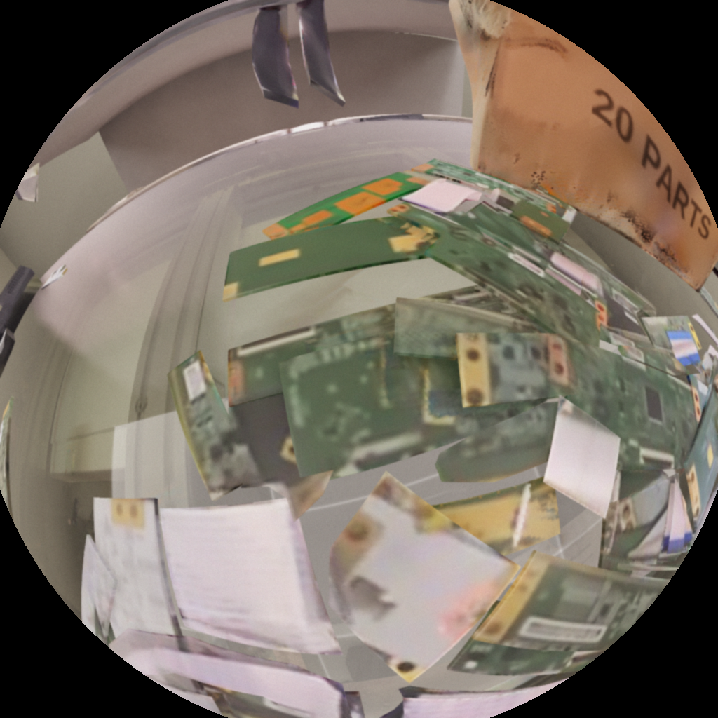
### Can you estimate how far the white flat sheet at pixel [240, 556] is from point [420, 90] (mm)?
Around 1102 mm.

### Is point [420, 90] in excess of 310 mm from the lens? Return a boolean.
True

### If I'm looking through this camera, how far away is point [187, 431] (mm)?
Around 79 mm.

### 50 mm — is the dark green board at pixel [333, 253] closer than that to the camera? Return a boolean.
False

